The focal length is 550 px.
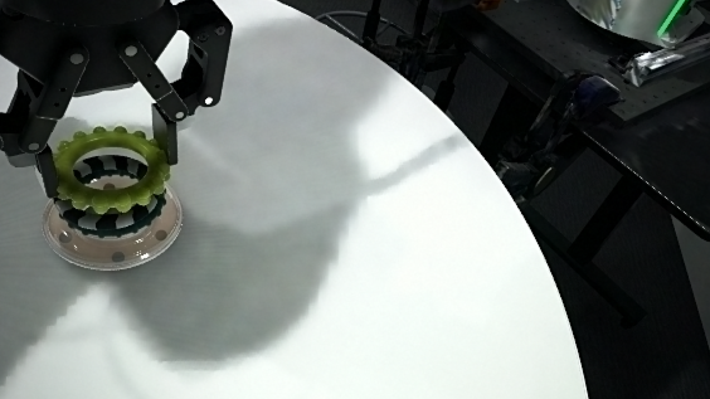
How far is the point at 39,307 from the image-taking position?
343 mm

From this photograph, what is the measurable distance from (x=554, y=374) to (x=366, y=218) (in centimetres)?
18.1

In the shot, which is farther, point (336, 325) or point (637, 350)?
point (637, 350)

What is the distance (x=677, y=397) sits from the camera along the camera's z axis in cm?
163.2

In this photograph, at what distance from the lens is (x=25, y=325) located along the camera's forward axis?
33.4 centimetres

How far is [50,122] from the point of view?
11.64 inches

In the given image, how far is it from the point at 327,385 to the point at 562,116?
37.9 cm

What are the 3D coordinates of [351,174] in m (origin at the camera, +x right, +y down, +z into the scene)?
(-0.002, -0.021, 0.475)

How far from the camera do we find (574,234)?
2.05 m

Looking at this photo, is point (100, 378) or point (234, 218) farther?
point (234, 218)

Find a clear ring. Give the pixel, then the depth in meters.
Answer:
[103,259], 0.354 meters

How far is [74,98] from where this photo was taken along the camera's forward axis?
0.47m

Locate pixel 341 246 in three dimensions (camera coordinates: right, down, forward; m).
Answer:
(-0.009, 0.035, 0.418)

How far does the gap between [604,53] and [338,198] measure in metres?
0.44

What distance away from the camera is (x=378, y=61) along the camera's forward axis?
1.996 feet

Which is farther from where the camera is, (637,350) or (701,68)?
(637,350)

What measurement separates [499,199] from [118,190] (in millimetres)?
308

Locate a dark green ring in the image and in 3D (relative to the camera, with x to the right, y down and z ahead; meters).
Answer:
(135, 227), at (-0.137, 0.017, 0.359)

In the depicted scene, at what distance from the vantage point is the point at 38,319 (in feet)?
1.11
